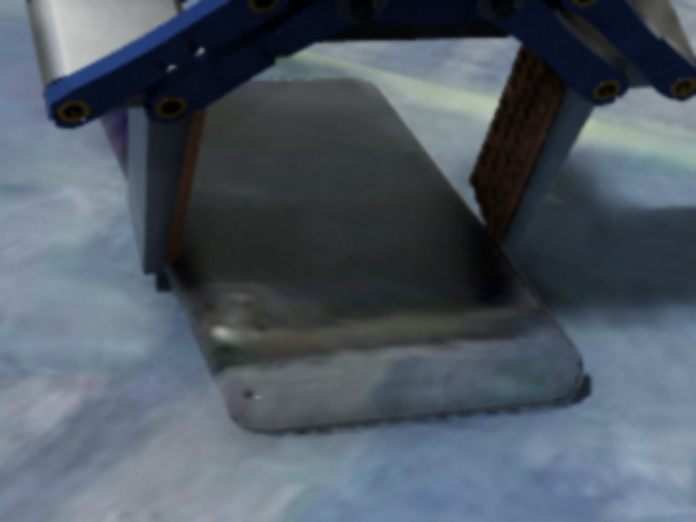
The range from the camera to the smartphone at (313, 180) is 44 cm.
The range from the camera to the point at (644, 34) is 36 cm.
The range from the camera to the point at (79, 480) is 34 cm.
